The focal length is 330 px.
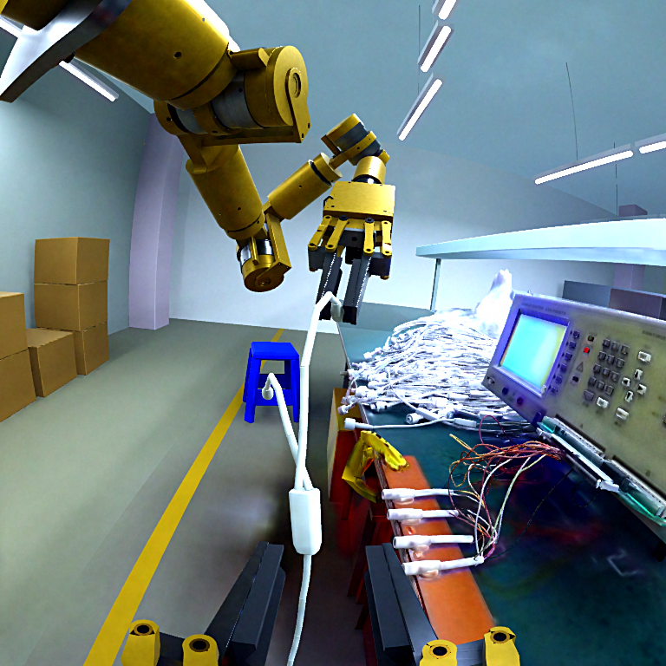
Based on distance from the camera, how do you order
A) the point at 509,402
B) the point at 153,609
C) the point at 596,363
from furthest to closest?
the point at 153,609 > the point at 509,402 > the point at 596,363

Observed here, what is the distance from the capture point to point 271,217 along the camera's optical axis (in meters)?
0.589

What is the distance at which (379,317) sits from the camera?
1.798 metres

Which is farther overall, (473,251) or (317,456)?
(317,456)

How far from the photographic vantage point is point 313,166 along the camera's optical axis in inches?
20.62

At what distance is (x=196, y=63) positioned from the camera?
189 mm

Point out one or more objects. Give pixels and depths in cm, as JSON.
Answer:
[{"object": "white branch cable", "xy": [302, 453], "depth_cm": 17.4}, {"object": "yellow clamp", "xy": [350, 474], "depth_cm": 45.5}, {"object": "white splitter", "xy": [303, 533], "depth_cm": 15.8}]

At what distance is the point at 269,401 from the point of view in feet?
6.527

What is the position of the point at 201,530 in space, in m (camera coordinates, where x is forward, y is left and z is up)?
(1.035, 0.508, -0.763)

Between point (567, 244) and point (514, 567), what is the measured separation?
933 mm

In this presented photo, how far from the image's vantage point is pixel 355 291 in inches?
10.95

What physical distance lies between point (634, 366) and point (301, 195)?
0.554 m

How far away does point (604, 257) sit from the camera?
2.464ft

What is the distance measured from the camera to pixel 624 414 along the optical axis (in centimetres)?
22.4

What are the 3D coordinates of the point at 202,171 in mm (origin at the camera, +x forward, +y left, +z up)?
(377, 174, 216)

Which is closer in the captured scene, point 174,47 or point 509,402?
point 174,47

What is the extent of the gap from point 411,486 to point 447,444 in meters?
0.147

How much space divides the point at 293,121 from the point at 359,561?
1021 mm
